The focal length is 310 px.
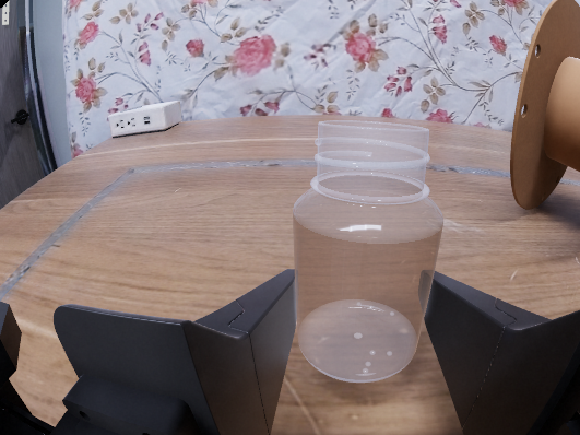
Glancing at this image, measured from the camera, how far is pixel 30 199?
32.3cm

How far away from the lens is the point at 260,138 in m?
0.427

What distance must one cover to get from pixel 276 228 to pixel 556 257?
0.209 m

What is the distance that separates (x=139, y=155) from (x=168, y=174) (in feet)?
0.408

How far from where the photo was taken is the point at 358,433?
9.1 cm

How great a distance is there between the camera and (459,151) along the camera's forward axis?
36.5cm

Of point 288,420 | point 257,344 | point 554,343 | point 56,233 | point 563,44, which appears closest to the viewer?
point 554,343

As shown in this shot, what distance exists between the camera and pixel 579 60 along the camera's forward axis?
139mm

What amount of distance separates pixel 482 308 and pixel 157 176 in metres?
0.337

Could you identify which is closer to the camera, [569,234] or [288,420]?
[288,420]

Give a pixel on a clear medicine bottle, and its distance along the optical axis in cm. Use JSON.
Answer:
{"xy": [377, 206], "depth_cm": 7.2}

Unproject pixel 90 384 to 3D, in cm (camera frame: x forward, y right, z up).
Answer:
(4.1, -3.7, -2.8)

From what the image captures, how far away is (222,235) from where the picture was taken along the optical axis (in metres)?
0.213

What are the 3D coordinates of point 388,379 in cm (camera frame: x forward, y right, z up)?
(10.9, 3.9, -6.7)

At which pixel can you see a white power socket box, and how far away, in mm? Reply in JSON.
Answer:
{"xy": [135, 116], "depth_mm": 521}

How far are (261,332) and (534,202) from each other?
0.908ft

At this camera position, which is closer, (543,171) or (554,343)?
(554,343)

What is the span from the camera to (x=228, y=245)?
202mm

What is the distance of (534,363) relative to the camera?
4.0 cm
